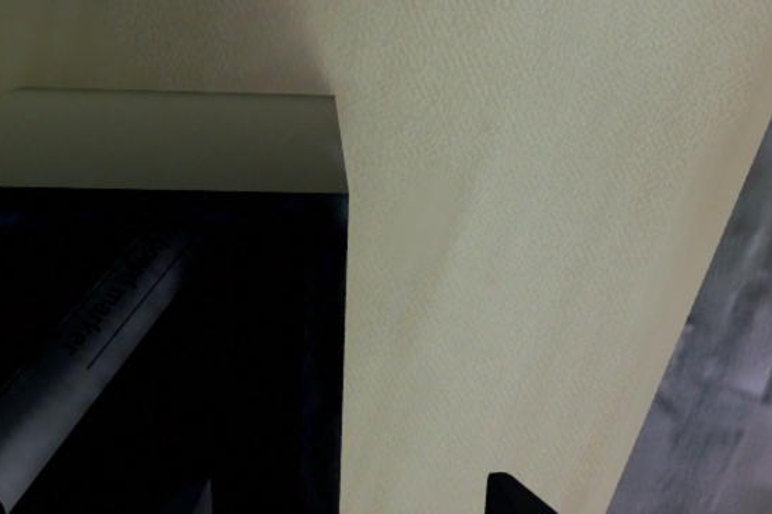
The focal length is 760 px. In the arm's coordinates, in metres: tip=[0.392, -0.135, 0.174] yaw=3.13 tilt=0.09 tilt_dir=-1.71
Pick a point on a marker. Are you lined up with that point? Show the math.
Marker: at (158, 264)
Spot straight below the gripper: (335, 243)
Offset right in the picture ≈ -0.042 m
Offset up in the picture ≈ 0.011 m (measured parallel to the ground, though from here the point appears below the landing spot)
Picture right, in the arm's axes = (cos(yaw), sin(yaw)) = (cos(3.13), sin(3.13)) = (-1.000, 0.012)
Picture up, in the arm's axes = (-sin(yaw), cos(yaw)) = (-0.012, -1.000)
Move = offset right · picture right + offset up · picture up = -0.042 · (-1.000, 0.012) + 0.011 · (-0.012, -1.000) = (0.042, -0.012) m
Target = tip + move = (0.392, -0.135) + (0.042, -0.012) = (0.434, -0.147) m
Length of the move = √(0.042² + (-0.012)²) = 0.044 m
Lined up (within 0.02 m)? 0.044 ≥ 0.02, so no
